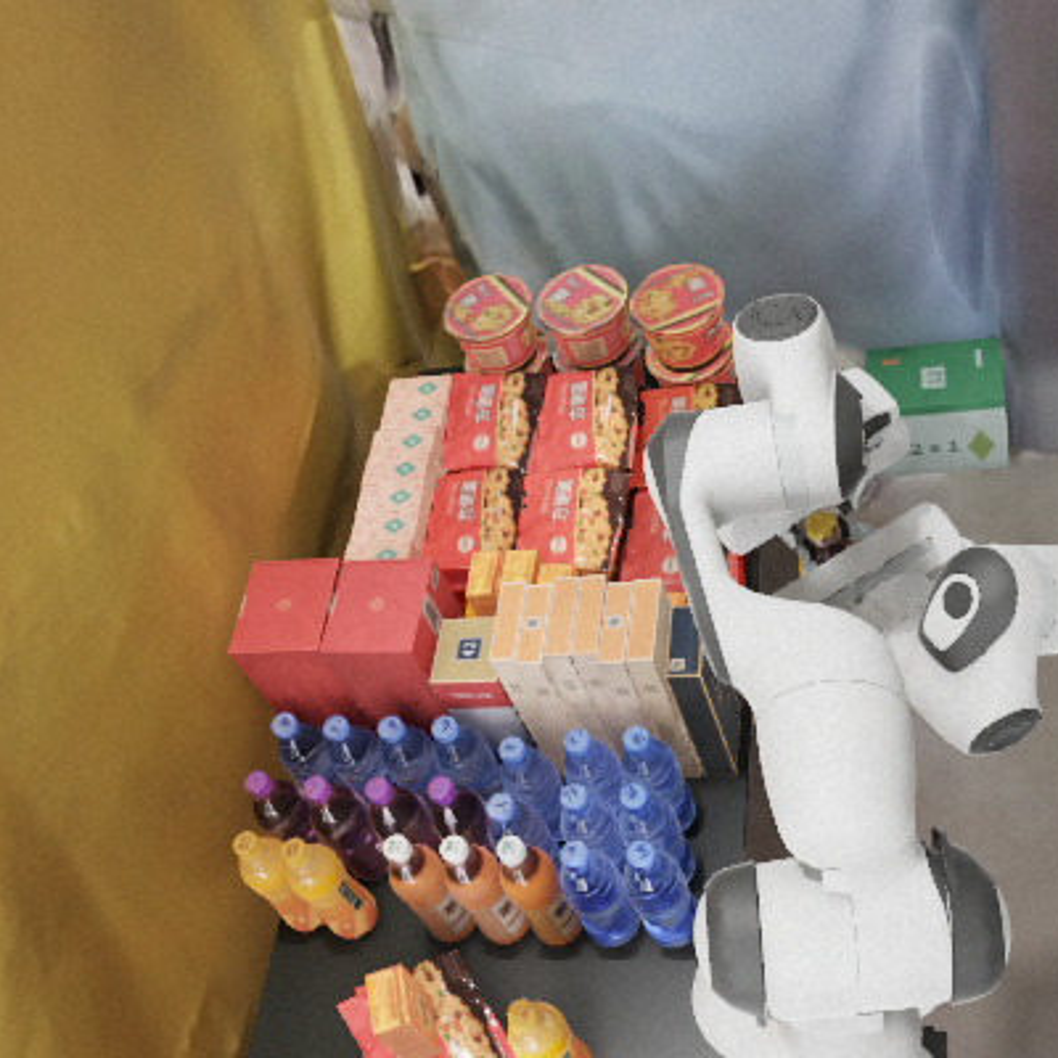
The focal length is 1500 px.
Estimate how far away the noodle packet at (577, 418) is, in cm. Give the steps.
Physical span ≈ 14.1 cm
Opposite edges: (540, 421), (637, 415)
Span in the image = √((637 - 540)² + (421 - 415)²) = 97 px
Distance from the camera = focal length · physical span / span in the image = 1500 · 14.1 / 97 = 218.0 cm
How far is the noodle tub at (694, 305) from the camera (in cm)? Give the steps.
Physical span ≈ 15.6 cm
Opposite edges: (677, 264), (677, 372)
Span in the image = 372 - 264 = 108 px
Distance from the camera = focal length · physical span / span in the image = 1500 · 15.6 / 108 = 216.7 cm
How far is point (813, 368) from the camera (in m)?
1.222
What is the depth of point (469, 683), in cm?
180.2
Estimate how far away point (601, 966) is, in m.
1.798
